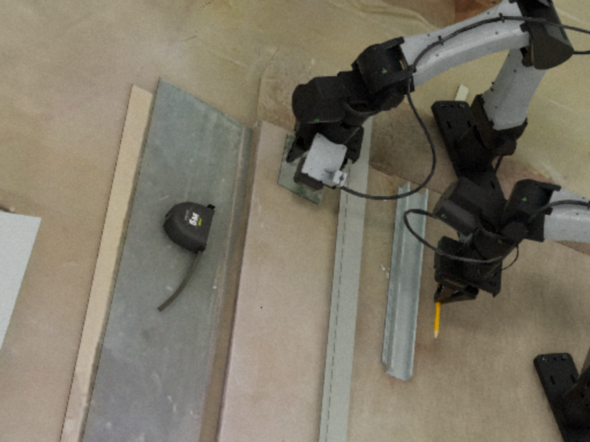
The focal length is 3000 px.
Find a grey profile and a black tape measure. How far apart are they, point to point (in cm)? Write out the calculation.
Grey profile: at (398, 326), depth ≈ 443.5 cm
Black tape measure: at (189, 234), depth ≈ 431.8 cm
Gap across the image ≈ 32.7 cm
Depth gap = 443.5 - 431.8 = 11.7 cm
Straight-line distance = √(gap across the image² + depth gap²) = √(32.7² + 11.7²) = 34.7 cm
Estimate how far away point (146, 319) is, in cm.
424.3
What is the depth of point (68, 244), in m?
4.244
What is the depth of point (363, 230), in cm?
446.8
